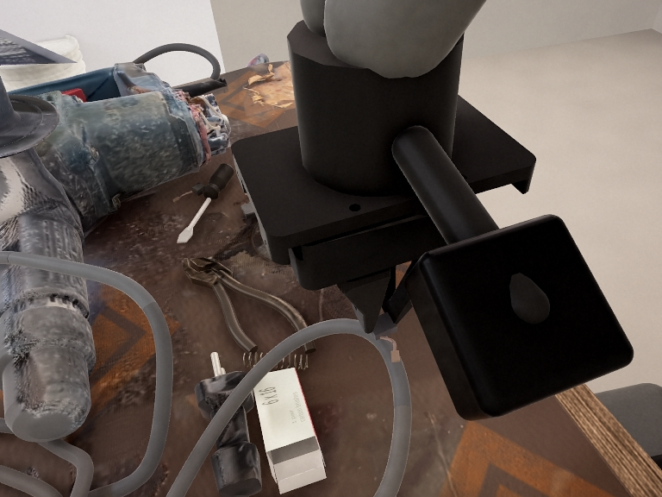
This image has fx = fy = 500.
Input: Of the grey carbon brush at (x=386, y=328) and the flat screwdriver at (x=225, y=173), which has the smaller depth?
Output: The grey carbon brush is nearer the lens.
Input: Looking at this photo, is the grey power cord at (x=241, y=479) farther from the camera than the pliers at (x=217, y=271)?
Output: Nope
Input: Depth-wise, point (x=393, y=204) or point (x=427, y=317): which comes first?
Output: Point (x=427, y=317) sits closer.
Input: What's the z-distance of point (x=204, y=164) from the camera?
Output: Approximately 504 millimeters.
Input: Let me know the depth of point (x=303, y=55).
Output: I'd estimate 151 millimeters.
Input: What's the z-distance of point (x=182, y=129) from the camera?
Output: The camera is 464 millimeters from point (x=182, y=129).
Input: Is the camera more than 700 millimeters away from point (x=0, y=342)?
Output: Nope
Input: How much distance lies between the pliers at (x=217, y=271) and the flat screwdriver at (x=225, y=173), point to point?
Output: The distance is about 128 millimeters.
